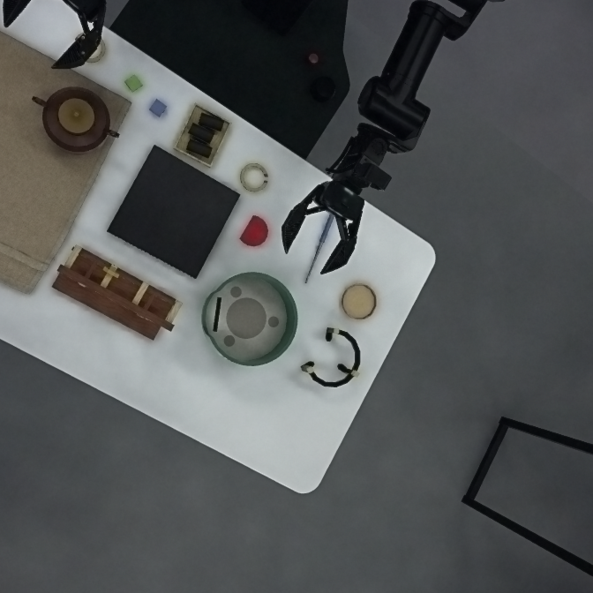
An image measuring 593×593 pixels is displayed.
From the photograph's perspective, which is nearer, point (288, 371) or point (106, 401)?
point (288, 371)

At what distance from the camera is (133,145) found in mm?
1305

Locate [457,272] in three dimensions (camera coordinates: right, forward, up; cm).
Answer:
(56.5, 239.9, 8.5)

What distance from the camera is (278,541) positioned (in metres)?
2.218

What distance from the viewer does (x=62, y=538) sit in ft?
6.632

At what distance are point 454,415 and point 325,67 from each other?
125.9 centimetres

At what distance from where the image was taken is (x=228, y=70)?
1.823 m

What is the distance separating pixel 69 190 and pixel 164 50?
2.232 feet

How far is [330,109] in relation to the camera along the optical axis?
6.264 feet

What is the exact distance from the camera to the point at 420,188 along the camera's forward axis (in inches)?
92.65

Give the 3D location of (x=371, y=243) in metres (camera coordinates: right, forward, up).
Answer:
(0.160, 1.449, 0.111)

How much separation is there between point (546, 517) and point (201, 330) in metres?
1.784

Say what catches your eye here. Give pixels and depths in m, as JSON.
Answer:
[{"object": "round green container", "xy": [244, 319], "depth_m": 1.326}, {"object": "red plate", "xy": [248, 237], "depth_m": 1.364}, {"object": "kettle", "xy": [73, 111], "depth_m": 1.182}, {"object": "black square slab", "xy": [193, 207], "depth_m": 1.325}, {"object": "peg stand", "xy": [148, 306], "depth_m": 1.251}, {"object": "small round disc", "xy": [357, 296], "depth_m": 1.435}]

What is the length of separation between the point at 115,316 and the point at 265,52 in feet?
3.076

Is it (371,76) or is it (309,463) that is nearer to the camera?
(309,463)

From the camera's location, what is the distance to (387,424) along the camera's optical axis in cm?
232.7

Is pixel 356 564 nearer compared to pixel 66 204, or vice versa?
pixel 66 204

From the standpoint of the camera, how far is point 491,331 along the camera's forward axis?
8.010ft
